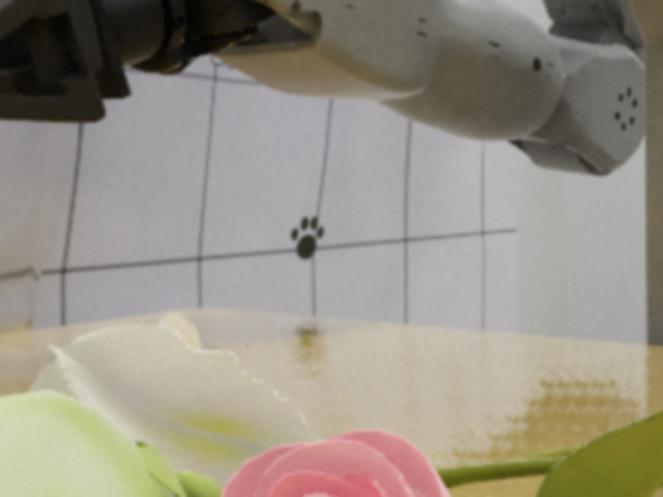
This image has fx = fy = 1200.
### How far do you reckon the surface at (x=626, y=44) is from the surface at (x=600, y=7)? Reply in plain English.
The surface at (x=626, y=44) and the surface at (x=600, y=7) are 5.0 cm apart.

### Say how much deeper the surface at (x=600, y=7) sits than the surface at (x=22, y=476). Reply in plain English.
The additional distance from the camera to the surface at (x=600, y=7), beyond the surface at (x=22, y=476), is 76.6 cm.

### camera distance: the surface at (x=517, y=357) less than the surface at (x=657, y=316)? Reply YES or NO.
YES.

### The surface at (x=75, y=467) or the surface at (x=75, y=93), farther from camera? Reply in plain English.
Measured from the camera, the farther of the surface at (x=75, y=467) and the surface at (x=75, y=93) is the surface at (x=75, y=93).

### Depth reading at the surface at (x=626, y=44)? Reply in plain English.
The camera is separated from the surface at (x=626, y=44) by 100.8 cm.

